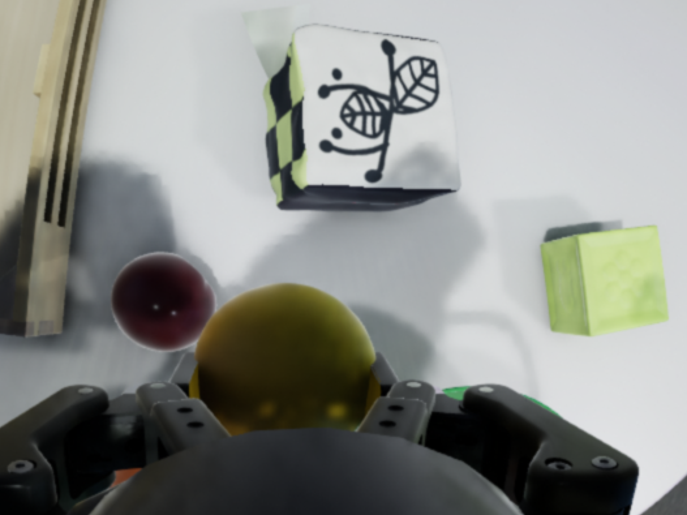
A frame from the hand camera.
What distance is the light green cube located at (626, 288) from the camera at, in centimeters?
30.2 centimeters
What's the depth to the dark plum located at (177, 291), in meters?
0.288 meters
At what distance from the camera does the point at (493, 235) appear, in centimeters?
35.3 centimeters
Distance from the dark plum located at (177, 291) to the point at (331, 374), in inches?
5.6 inches
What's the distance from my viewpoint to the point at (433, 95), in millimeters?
274 millimeters
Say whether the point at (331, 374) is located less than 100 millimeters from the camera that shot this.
nope
